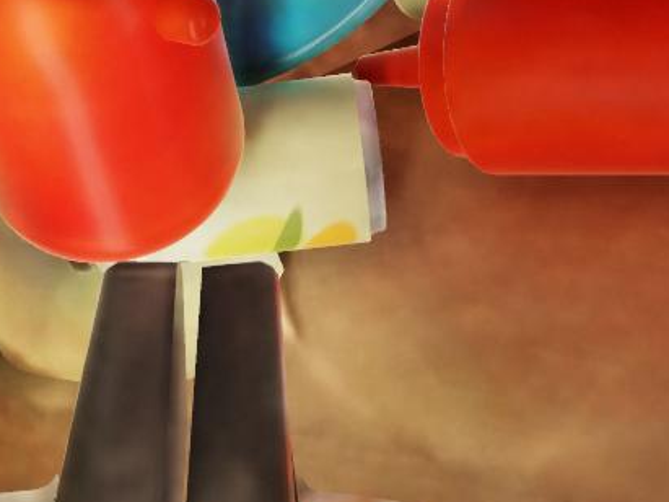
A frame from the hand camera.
The approach depth from the fingertips to the point at 549,28 is about 6.1 cm.
The distance between the lens and the point at 461,31 is 15.2 cm.
Horizontally, the point at 461,31 is offset from the gripper to the right.
